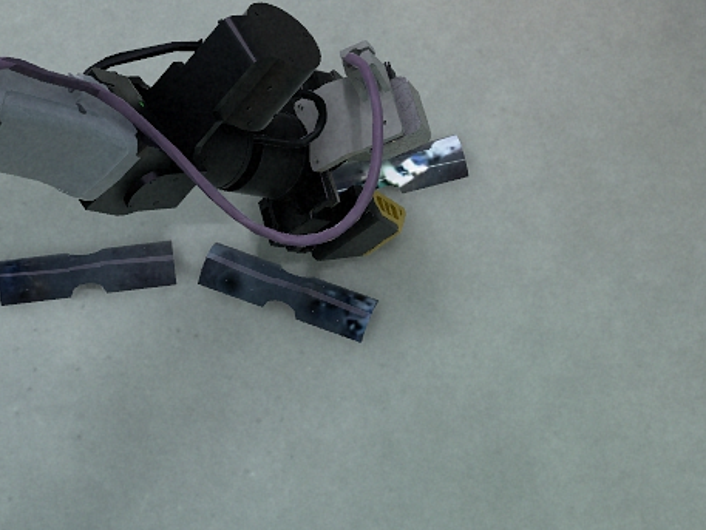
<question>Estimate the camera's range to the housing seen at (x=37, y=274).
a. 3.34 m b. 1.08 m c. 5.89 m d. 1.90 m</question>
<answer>d.</answer>
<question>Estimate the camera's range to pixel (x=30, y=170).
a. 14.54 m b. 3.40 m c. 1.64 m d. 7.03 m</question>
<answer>c.</answer>
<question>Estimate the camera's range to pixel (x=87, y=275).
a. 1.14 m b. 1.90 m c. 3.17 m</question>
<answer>b.</answer>
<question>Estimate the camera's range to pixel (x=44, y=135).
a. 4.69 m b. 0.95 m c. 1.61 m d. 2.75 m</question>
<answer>c.</answer>
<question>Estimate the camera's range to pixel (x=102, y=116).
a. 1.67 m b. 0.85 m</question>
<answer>a.</answer>
